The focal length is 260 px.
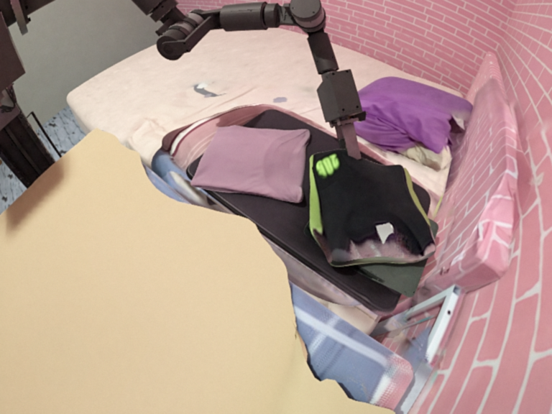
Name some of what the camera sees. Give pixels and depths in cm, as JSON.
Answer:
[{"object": "purple pillow", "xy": [402, 101], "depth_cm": 76.9}, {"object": "crumpled cloth", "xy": [415, 154], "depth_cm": 74.3}]

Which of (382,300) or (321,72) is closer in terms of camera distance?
(382,300)

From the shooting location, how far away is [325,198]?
0.459 m

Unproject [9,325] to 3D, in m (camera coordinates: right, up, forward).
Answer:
(-0.355, -0.157, 0.181)

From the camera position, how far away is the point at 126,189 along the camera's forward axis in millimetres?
307

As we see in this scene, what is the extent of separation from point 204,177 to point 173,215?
24.0 centimetres

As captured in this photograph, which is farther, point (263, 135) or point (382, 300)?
point (263, 135)

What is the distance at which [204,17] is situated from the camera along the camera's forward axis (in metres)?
0.453

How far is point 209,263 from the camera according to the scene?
0.256 m

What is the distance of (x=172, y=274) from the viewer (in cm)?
24.7

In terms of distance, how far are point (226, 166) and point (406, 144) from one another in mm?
591

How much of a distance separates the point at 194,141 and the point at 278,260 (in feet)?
1.484

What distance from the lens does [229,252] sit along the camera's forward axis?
0.264m

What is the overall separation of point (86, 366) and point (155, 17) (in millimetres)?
598

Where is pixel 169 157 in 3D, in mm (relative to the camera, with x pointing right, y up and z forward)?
(-273, 129, 616)

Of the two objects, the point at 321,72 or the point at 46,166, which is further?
the point at 46,166

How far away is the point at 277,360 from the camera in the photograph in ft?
0.672

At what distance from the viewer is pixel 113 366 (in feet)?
0.611
